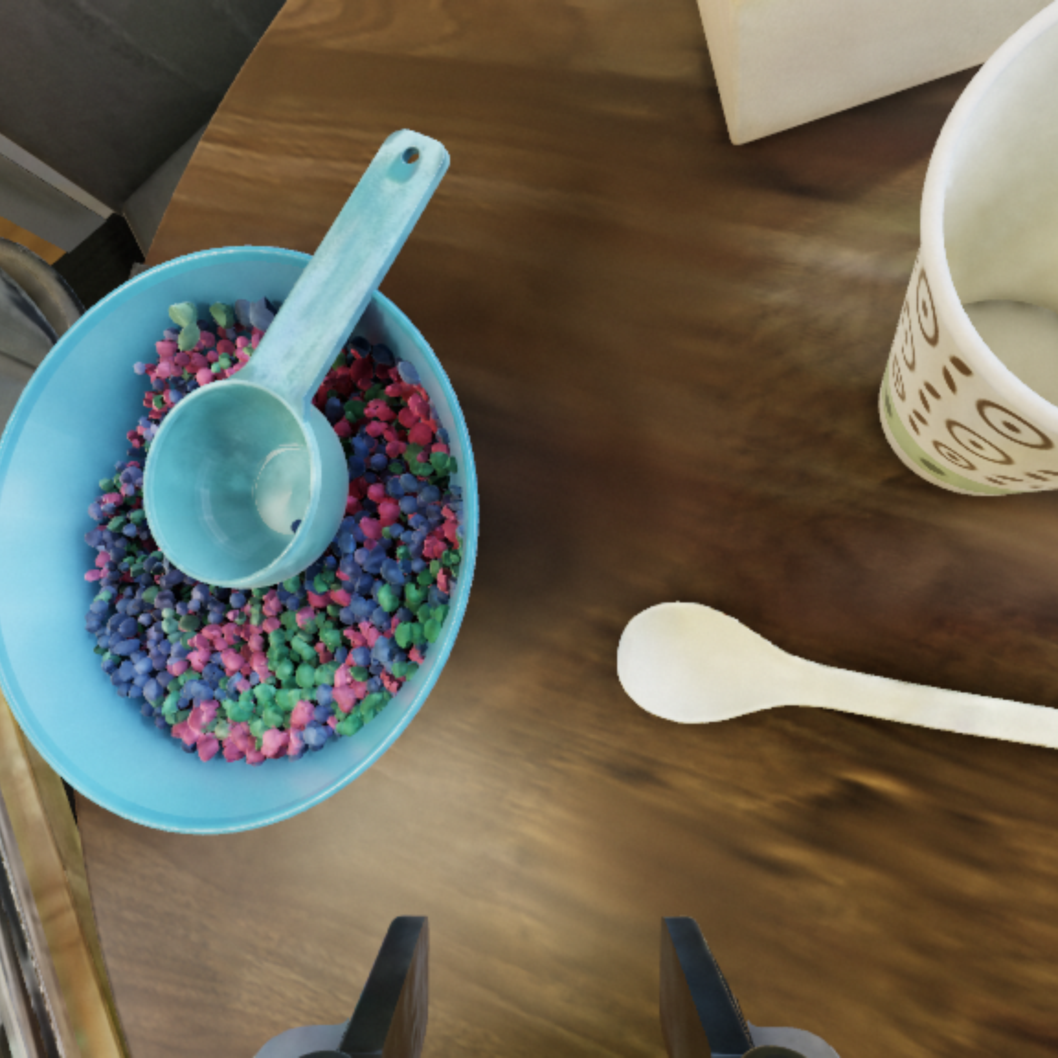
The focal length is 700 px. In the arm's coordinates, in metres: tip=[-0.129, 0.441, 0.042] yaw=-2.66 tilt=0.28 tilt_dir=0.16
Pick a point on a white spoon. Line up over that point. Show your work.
White spoon: at (669, 662)
Going straight down, the gripper lands at: (620, 811)
Offset right in the image ≈ 0.017 m
Offset up in the image ≈ 0.049 m
Image right, in the arm's axes = (cos(yaw), sin(yaw)) = (cos(-2.66), sin(-2.66)) = (-0.886, -0.463)
Image up, in the arm's axes = (-sin(yaw), cos(yaw)) = (0.463, -0.886)
Move = offset right × image right + offset up × image up = 0.017 × (-0.886, -0.463) + 0.049 × (0.463, -0.886) = (0.008, -0.051) m
New position = tip + move = (-0.129, 0.441) + (0.008, -0.051) = (-0.121, 0.390) m
Length of the move = √(0.008² + (-0.051)²) = 0.052 m
Lined up already (within 0.02 m)? 0.052 ≥ 0.02, so no
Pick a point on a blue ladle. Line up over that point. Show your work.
Blue ladle: at (267, 454)
Going straight down, the gripper lands at: (620, 811)
Offset right in the image ≈ -0.112 m
Offset up in the image ≈ 0.117 m
Image right, in the arm's axes = (cos(yaw), sin(yaw)) = (cos(-2.66), sin(-2.66)) = (-0.886, -0.463)
Image up, in the arm's axes = (-sin(yaw), cos(yaw)) = (0.463, -0.886)
Move = offset right × image right + offset up × image up = -0.112 × (-0.886, -0.463) + 0.117 × (0.463, -0.886) = (0.153, -0.052) m
New position = tip + move = (-0.129, 0.441) + (0.153, -0.052) = (0.024, 0.389) m
Length of the move = √(0.153² + (-0.052)²) = 0.162 m
Lined up already (within 0.02 m)? 0.162 ≥ 0.02, so no
